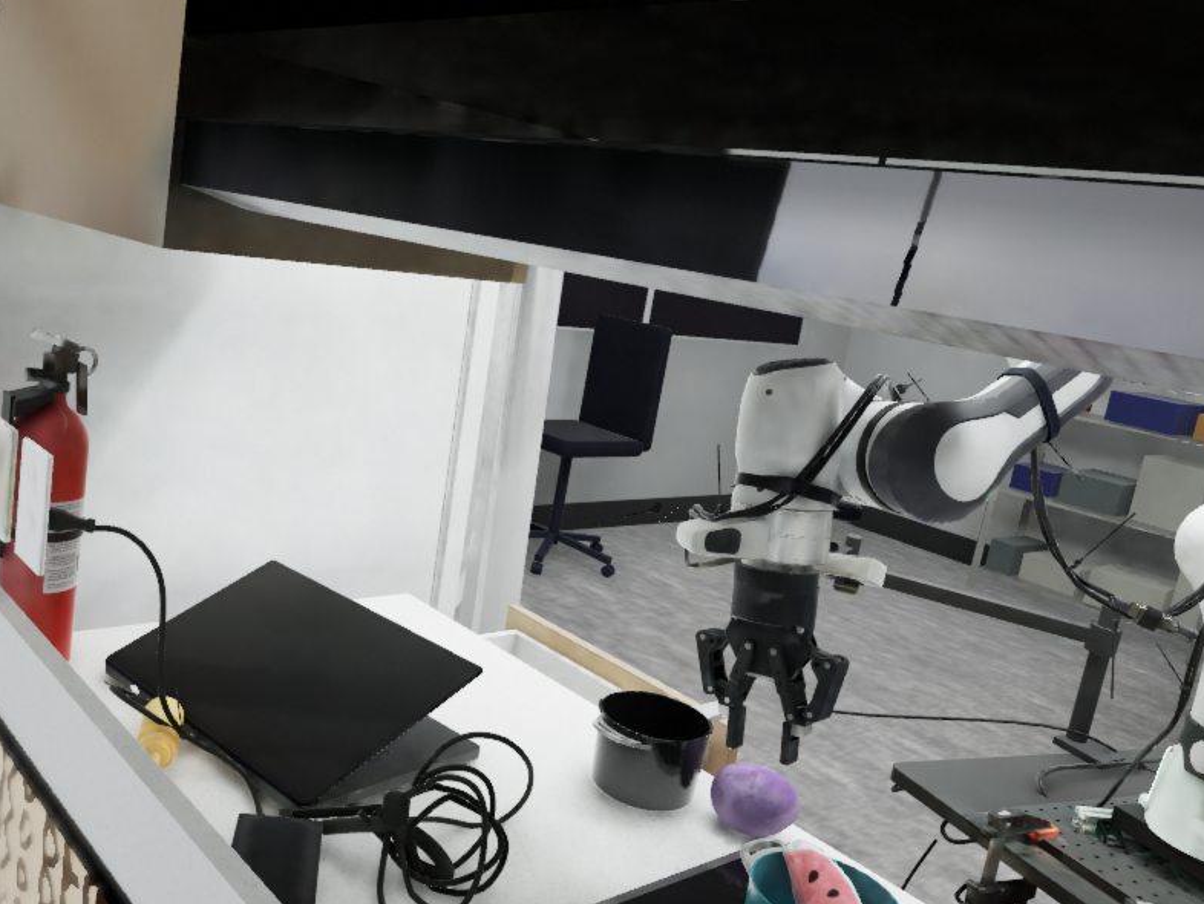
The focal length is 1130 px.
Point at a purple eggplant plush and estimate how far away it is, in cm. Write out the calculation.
Position in the image: (748, 795)
Edges: (727, 824), (778, 773)
Size in pixels = √((778 - 727)² + (824 - 773)²) = 72 px
Physical size ≈ 7.0 cm
Depth = focal length · physical size / size in pixels = 1130 · 7.0 / 72 = 109.9 cm
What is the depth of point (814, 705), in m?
0.976
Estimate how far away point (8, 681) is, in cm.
110.2
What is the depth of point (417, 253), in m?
0.957
